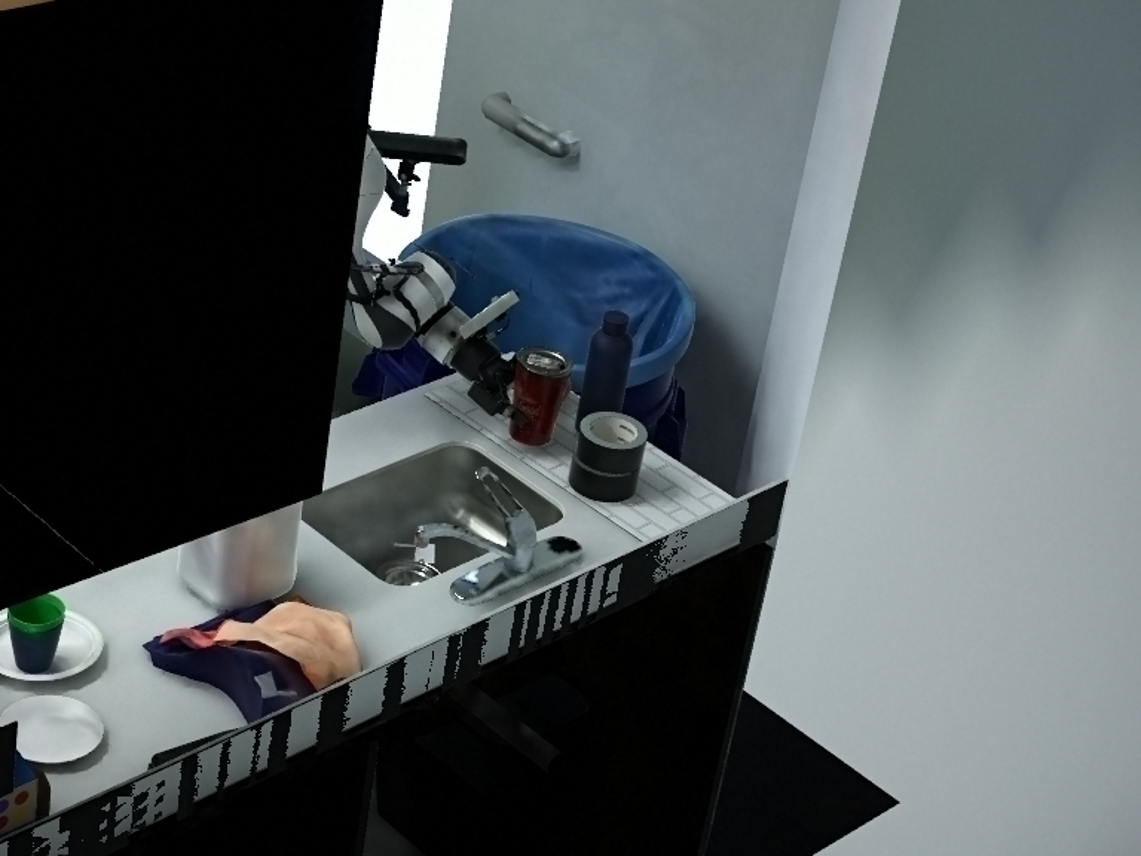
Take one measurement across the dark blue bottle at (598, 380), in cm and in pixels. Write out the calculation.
Physical size ≈ 7.1 cm
Edges: (583, 378), (626, 386)
Size in the image = √((626 − 583)² + (386 − 378)²) = 44 px
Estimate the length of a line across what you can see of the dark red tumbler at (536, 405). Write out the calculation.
Physical size ≈ 7.8 cm
Edges: (512, 400), (559, 411)
Size in the image = √((559 − 512)² + (411 − 400)²) = 48 px
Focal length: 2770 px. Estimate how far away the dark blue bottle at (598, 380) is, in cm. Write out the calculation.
Distance = focal length × physical size ÷ size in the image = 2770 × 7.1 ÷ 44 = 447.0 cm
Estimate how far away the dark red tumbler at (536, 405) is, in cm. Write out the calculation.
Distance = focal length × physical size ÷ size in the image = 2770 × 7.8 ÷ 48 = 450.1 cm
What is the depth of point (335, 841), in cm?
399.0
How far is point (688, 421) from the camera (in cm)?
542.1
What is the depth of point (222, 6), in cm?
300.4
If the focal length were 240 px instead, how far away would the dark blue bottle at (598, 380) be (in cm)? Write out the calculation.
Distance = focal length × physical size ÷ size in the image = 240 × 7.1 ÷ 44 = 38.7 cm
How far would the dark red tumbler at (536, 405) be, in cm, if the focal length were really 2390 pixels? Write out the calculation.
Distance = focal length × physical size ÷ size in the image = 2390 × 7.8 ÷ 48 = 388.4 cm
